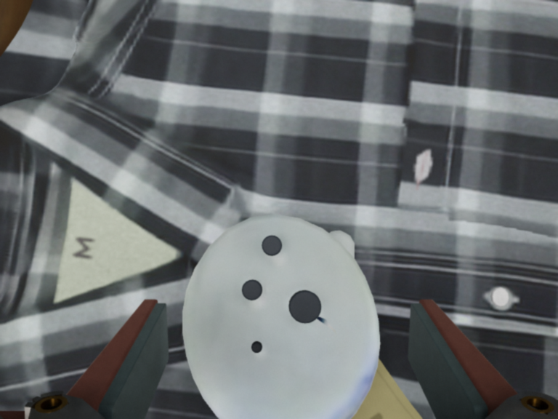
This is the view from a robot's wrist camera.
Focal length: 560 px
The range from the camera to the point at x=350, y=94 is 27.7 cm.
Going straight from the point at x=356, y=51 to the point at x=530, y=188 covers 10.8 cm.
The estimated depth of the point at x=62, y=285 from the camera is 26.5 cm.
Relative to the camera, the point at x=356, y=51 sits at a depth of 27.8 cm.
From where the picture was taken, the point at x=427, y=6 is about 27.9 cm away.
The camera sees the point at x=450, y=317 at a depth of 26.7 cm.
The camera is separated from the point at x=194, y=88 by 27.4 cm.
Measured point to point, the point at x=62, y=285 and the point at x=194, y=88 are 11.3 cm apart.
